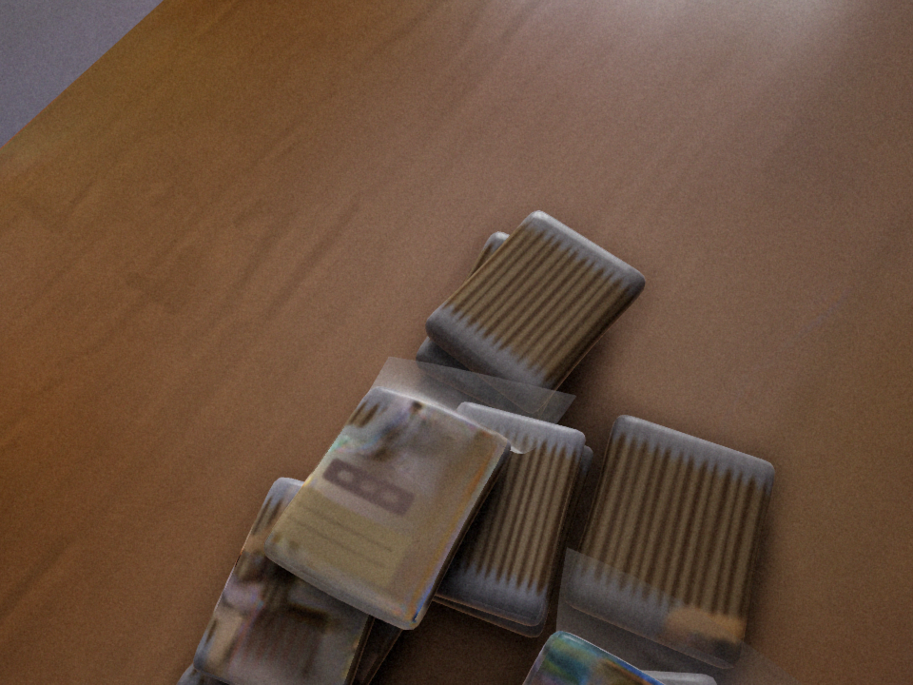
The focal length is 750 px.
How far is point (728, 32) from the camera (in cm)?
37.2
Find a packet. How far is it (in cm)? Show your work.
Location: (514, 312)
Endpoints: (486, 261), (587, 352)
Apparent span = sqrt((587 - 486)**2 + (352 - 261)**2) = 136 px
Real span ~ 5.2 cm
Depth = focal length * real span / apparent span = 750 * 5.2 / 136 = 28.7 cm
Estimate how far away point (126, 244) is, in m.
0.359
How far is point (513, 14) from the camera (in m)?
0.396
